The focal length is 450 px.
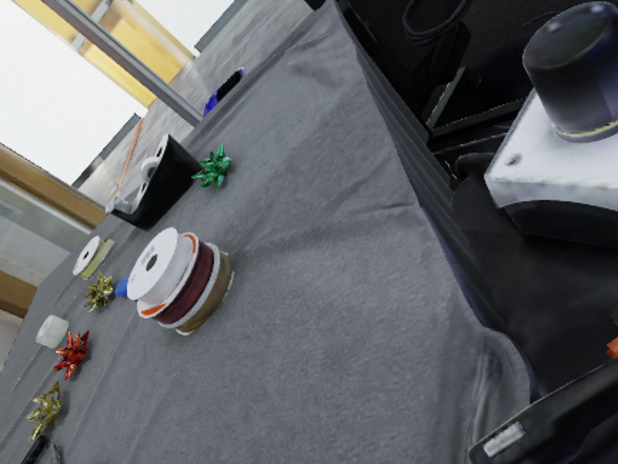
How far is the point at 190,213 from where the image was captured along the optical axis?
24.77 inches

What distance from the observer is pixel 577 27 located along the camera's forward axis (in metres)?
0.185

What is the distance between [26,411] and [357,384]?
63.4 centimetres

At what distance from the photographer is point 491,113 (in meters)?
1.248

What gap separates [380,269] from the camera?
32.4 centimetres

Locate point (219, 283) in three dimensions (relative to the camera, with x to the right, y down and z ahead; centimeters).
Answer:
(-9.0, 5.1, 44.2)

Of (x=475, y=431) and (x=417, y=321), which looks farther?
(x=417, y=321)

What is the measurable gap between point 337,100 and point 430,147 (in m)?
0.861

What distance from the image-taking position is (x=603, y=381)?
0.160m

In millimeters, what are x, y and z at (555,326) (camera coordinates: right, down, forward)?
(120, 47, 223)

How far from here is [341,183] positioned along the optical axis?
0.415 m

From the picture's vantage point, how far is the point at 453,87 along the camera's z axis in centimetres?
143.0

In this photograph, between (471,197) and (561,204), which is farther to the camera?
(471,197)

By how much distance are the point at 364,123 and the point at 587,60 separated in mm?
275

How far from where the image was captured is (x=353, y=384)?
11.15 inches

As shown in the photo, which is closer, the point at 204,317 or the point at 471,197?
the point at 471,197

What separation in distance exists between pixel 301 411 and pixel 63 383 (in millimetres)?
485

